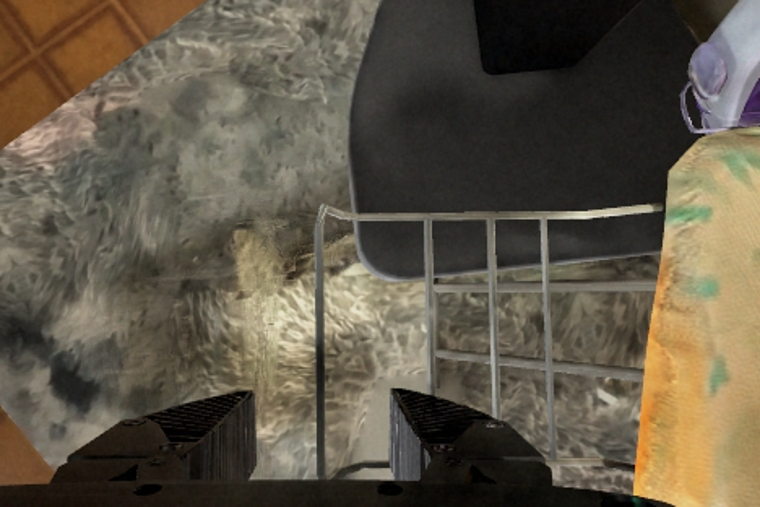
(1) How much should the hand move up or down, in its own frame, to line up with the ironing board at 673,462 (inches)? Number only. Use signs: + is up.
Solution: -1.0
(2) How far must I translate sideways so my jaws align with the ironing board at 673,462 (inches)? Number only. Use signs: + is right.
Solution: 5.8
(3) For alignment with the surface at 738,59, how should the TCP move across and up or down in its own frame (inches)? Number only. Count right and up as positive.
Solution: 7.8, 6.3
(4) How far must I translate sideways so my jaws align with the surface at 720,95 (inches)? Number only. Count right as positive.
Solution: 8.3
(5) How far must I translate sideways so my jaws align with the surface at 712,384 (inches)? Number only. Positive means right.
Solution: 6.5
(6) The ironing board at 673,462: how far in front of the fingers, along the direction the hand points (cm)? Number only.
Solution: 3.3
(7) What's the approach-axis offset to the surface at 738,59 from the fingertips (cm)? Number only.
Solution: 4.8
